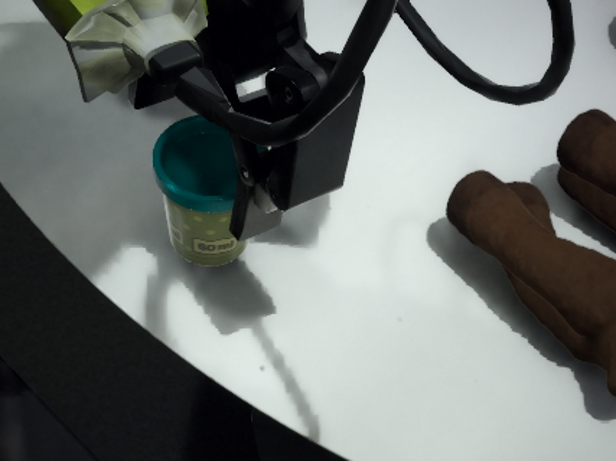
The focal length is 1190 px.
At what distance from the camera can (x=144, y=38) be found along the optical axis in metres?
0.306

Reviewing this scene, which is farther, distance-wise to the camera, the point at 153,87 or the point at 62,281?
the point at 62,281

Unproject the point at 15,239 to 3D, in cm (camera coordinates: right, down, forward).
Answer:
(-35.5, 1.1, 145.2)

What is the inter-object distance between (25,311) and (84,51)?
1126 mm

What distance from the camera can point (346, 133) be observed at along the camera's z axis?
42.2 cm

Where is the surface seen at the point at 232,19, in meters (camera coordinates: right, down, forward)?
(-0.026, -0.074, 0.419)

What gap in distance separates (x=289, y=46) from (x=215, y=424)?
3.120 ft

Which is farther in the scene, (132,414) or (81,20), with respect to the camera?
(132,414)

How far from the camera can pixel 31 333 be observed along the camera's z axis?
1370 millimetres

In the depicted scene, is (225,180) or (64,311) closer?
(225,180)

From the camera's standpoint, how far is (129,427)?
130.5 cm

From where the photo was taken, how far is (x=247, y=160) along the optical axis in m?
0.443

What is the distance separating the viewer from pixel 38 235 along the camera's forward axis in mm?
1459

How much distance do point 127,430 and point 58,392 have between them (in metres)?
0.091

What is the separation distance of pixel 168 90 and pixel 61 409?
2.800 feet

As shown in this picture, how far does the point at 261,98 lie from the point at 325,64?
0.138 ft

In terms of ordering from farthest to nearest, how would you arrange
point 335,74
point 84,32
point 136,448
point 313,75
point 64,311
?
point 64,311 → point 136,448 → point 313,75 → point 84,32 → point 335,74

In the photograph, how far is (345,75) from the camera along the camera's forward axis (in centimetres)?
25.0

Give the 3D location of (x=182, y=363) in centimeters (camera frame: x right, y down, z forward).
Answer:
(-14.3, 15.2, 136.2)

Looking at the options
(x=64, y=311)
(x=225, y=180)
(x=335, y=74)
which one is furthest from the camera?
(x=64, y=311)

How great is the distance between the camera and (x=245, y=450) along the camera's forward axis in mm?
1299

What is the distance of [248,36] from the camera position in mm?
415

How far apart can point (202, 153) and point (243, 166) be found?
0.263 ft
